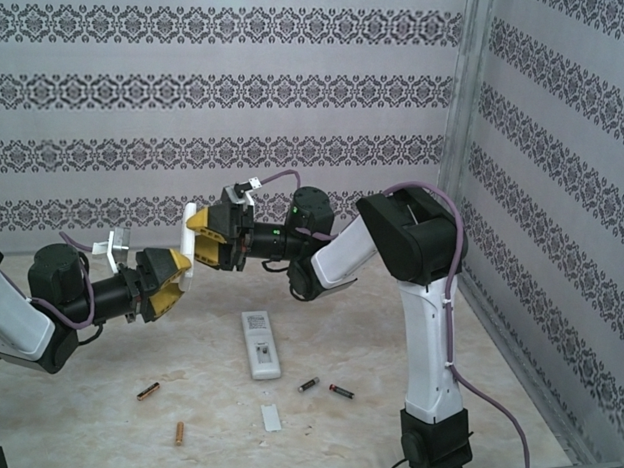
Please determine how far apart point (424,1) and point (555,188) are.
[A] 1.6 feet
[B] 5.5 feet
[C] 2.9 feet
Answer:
A
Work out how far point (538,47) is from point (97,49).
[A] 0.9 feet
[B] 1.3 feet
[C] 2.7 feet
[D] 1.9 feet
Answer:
C
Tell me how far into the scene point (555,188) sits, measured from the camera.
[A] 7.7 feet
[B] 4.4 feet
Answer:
B
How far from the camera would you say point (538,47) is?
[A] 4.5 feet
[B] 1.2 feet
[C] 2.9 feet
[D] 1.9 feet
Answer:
A
